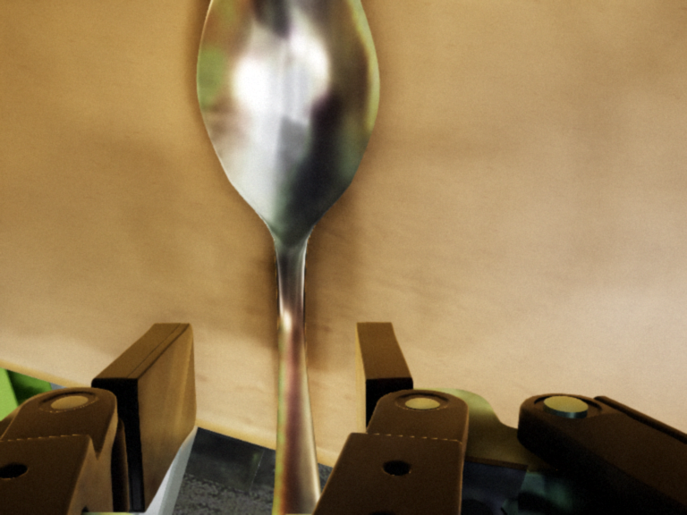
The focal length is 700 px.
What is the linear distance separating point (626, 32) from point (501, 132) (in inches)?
1.24

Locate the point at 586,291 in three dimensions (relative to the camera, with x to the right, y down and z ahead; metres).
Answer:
(0.053, 0.007, 0.153)

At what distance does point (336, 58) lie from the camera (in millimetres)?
137

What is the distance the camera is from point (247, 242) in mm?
151

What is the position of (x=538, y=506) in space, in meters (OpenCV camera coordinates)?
(0.024, 0.031, 0.086)

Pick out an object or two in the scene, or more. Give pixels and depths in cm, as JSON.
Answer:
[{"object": "metal spoon", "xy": [289, 80], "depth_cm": 14.2}]

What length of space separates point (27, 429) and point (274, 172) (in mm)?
74

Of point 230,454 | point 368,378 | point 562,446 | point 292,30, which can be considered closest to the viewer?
point 562,446

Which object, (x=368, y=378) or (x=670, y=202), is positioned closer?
(x=368, y=378)

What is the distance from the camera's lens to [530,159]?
0.147 m

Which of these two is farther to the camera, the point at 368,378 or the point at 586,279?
the point at 586,279

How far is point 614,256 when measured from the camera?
15.1cm

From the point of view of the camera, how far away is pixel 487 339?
155 mm

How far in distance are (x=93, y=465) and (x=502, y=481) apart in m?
0.048

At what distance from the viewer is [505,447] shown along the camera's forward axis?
0.092m

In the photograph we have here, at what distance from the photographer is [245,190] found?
14.3cm

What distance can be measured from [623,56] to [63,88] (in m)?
0.115

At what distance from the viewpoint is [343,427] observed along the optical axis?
0.160m
